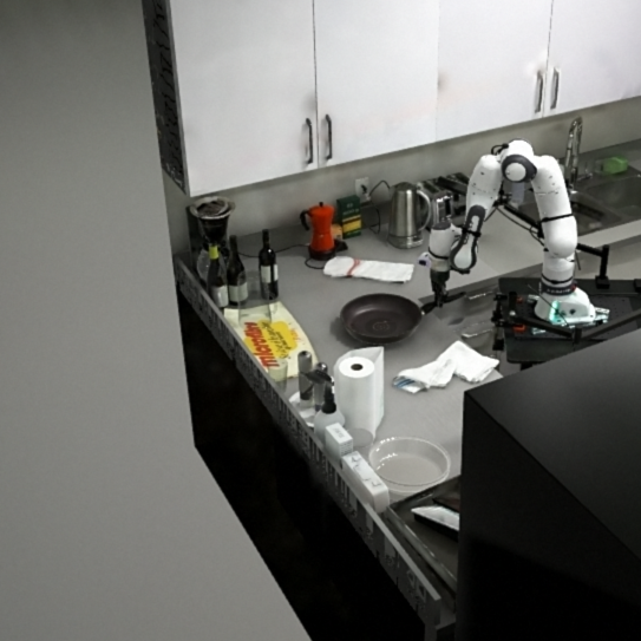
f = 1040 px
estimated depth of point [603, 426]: 214 cm
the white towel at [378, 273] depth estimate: 435 cm
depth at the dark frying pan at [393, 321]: 405 cm
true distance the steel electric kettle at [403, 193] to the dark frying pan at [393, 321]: 67 cm
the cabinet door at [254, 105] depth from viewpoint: 384 cm
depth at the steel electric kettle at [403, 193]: 443 cm
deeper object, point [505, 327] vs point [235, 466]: point [235, 466]
